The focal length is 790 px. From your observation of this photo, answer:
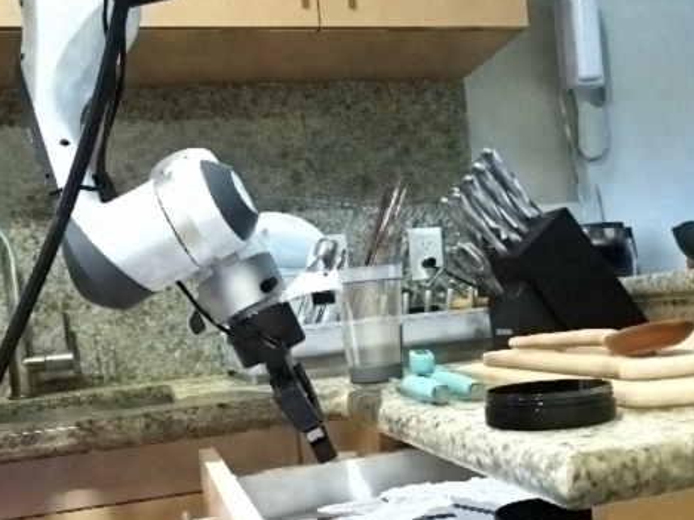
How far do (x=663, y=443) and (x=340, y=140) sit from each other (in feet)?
4.18

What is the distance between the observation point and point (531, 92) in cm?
184.1

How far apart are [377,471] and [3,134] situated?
1044mm

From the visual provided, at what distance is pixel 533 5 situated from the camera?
186.0 centimetres

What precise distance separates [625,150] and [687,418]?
4.729 feet

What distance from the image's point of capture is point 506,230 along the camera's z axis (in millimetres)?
1156

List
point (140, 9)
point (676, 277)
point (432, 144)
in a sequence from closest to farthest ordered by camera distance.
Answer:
1. point (140, 9)
2. point (676, 277)
3. point (432, 144)

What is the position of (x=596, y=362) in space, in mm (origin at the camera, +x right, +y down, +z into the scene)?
(226, 93, 710)

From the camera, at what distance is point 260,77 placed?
164.2 centimetres

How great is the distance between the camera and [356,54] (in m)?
1.55

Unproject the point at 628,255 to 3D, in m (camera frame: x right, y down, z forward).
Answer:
(0.559, -0.008, 1.579)

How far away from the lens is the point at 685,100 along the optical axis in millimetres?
1943

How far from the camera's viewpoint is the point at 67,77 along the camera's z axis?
749 millimetres

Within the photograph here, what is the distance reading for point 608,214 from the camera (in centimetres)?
186.4

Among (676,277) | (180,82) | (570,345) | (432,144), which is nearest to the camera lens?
(570,345)

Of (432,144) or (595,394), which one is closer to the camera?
(595,394)

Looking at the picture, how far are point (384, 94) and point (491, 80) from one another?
0.26 metres

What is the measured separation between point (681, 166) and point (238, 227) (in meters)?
1.50

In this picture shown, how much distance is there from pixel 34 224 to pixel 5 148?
151mm

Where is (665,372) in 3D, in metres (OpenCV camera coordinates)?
(0.264, 0.094, 0.650)

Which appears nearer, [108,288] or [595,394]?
[595,394]

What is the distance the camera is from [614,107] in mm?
1892

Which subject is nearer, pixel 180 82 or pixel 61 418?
pixel 61 418
